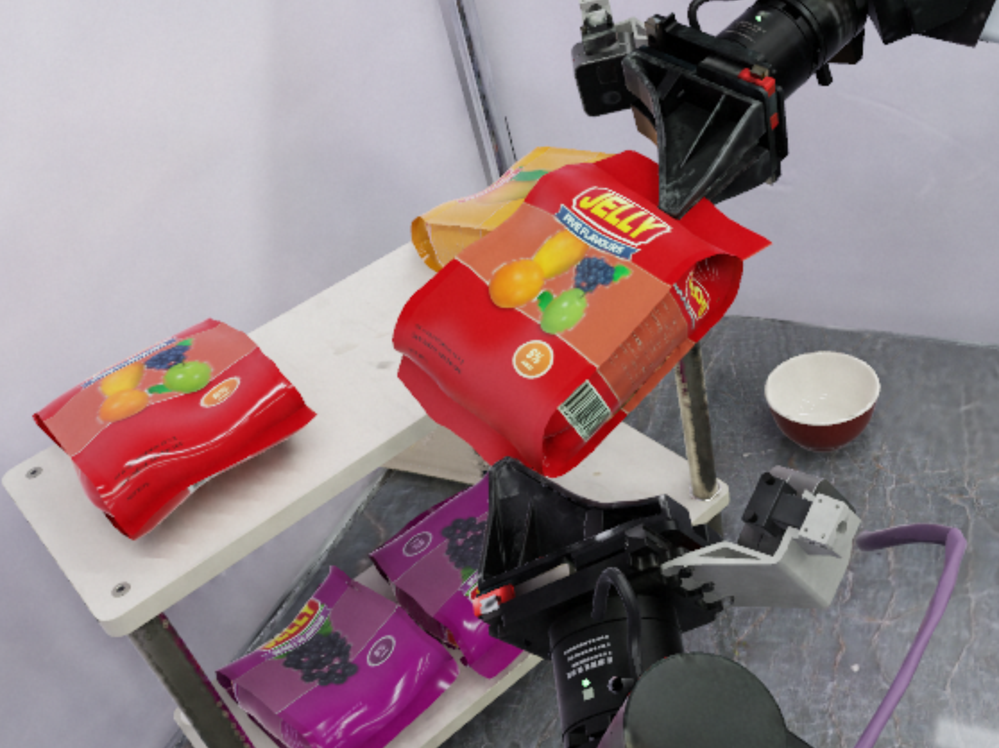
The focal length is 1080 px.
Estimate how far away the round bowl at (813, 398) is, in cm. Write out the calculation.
Real size ≈ 11.0 cm
Opposite edges: (766, 401), (877, 401)
Size in pixels = 877 - 766 = 111 px
Distance = focal length × real size / size in pixels = 1080 × 11.0 / 111 = 107.0 cm
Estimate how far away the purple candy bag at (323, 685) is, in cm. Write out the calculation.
Real size ≈ 14.2 cm
Opposite edges: (269, 736), (404, 612)
Size in pixels = √((404 - 269)² + (736 - 612)²) = 183 px
Distance = focal length × real size / size in pixels = 1080 × 14.2 / 183 = 83.8 cm
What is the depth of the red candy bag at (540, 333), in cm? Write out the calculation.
Real size ≈ 16.1 cm
Opposite edges: (448, 429), (660, 210)
Size in pixels = √((660 - 448)² + (429 - 210)²) = 305 px
Distance = focal length × real size / size in pixels = 1080 × 16.1 / 305 = 57.0 cm
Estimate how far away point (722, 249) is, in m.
0.563
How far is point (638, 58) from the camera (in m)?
0.643
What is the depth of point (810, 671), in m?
0.929
